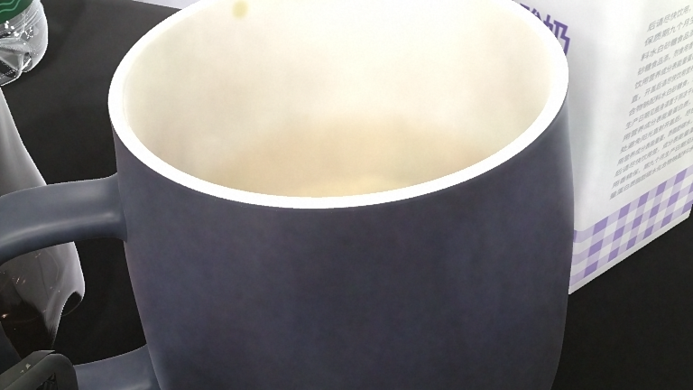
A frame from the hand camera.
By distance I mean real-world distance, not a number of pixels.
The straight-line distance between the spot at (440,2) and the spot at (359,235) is seven centimetres.
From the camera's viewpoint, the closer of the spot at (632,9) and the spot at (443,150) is the spot at (632,9).
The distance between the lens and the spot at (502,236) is twelve centimetres.
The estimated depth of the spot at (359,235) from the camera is eleven centimetres.
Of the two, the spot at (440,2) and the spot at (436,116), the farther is the spot at (436,116).
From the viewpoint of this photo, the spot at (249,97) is eighteen centimetres away.
